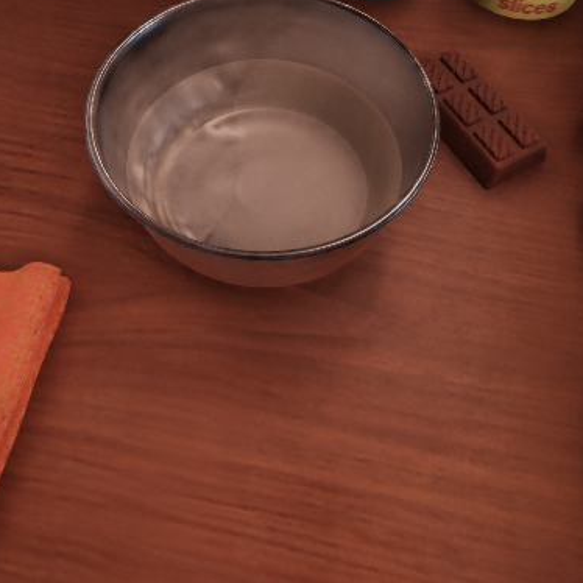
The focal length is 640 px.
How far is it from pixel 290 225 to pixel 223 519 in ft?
0.36

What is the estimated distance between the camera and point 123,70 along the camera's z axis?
22.9 cm

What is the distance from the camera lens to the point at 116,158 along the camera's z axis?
0.23 meters

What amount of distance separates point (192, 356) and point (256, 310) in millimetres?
28

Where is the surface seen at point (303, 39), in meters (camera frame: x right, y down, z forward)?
(0.005, -0.102, 0.255)

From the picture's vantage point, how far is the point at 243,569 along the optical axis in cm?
20.0

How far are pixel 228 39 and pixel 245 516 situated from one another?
7.03 inches

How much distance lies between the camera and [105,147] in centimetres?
21.6

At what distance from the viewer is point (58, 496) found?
0.21 m

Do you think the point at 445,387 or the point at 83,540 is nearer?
the point at 83,540

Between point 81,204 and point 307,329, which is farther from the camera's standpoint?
point 81,204

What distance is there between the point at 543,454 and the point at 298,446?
8.2 centimetres

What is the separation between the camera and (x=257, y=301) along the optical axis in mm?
238

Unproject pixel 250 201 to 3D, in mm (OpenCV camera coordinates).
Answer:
(-16, -36, 256)

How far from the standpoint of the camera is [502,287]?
9.58 inches

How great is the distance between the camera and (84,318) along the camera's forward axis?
0.766 ft

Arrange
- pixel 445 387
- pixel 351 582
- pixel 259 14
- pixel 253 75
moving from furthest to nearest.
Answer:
pixel 253 75, pixel 259 14, pixel 445 387, pixel 351 582
